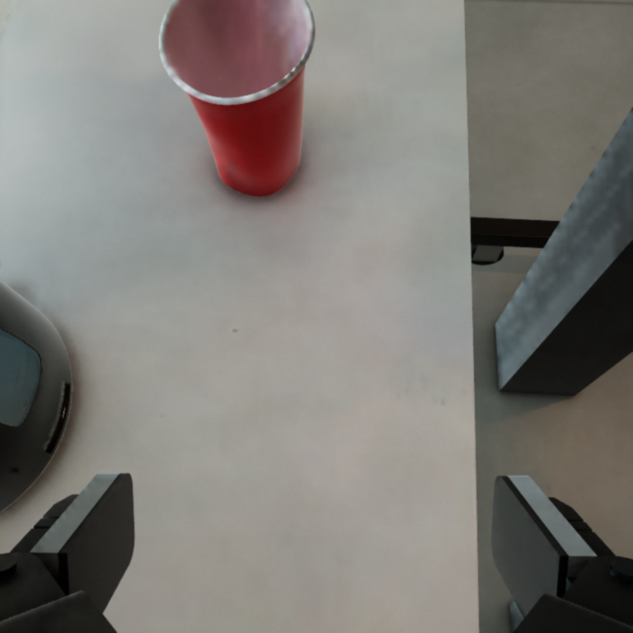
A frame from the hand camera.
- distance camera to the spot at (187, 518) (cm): 35.6
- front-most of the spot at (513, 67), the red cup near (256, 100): red cup near (256, 100)
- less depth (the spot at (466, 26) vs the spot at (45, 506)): spot at (45, 506)
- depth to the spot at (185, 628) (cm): 33.3
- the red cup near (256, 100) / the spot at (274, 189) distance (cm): 10.3
